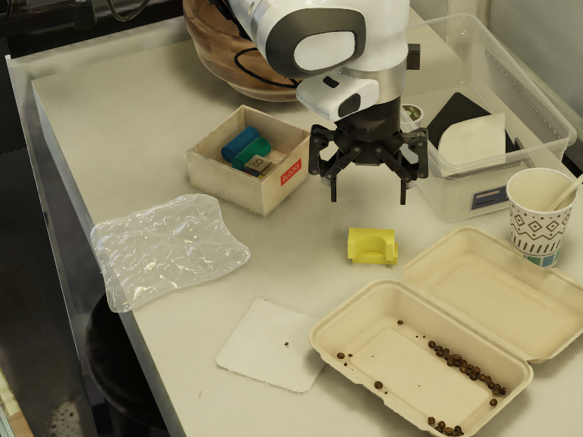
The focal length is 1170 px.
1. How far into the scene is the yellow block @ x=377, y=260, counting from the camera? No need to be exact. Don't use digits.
One hundred fifty-four centimetres.
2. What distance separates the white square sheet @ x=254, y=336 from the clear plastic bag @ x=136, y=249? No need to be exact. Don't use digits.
Twenty-one centimetres.
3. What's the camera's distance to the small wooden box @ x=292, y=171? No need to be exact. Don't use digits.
One hundred sixty-four centimetres.
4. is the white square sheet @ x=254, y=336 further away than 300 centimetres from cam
No.
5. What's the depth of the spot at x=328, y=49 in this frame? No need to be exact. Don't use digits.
One hundred twenty-four centimetres.
